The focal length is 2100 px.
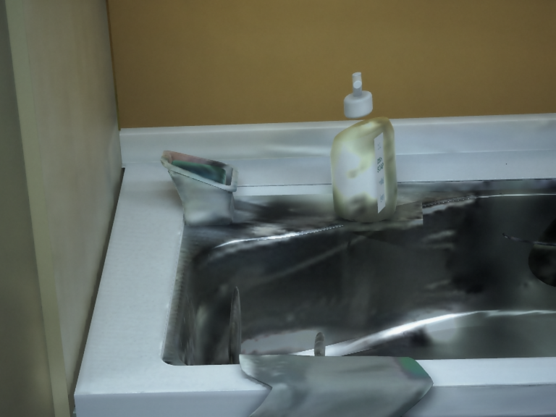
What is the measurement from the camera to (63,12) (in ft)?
8.002

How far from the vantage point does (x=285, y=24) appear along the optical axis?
9.264 ft

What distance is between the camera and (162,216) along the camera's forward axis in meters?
2.758

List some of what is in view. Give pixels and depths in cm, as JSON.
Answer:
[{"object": "sponge holder", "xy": [218, 209], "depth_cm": 275.7}, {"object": "soap bottle", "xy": [356, 161], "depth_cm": 270.2}]

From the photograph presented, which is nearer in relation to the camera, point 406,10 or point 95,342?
point 95,342

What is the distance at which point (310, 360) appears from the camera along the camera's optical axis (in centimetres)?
239.4

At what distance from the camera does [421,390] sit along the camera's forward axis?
2.337 meters

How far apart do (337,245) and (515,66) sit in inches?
13.82

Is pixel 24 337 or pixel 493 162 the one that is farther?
pixel 493 162

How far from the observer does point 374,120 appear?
8.913 feet

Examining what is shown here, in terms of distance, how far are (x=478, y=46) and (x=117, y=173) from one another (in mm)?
520

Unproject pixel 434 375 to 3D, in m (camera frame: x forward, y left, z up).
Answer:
(2.366, -0.177, -0.188)

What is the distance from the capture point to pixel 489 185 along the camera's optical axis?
2.808 metres

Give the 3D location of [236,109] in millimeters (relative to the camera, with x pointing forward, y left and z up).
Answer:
(2883, 57, 136)

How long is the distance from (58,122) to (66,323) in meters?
0.230

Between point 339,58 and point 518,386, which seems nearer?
point 518,386

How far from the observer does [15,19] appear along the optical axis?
2179mm

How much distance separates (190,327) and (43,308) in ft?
1.091
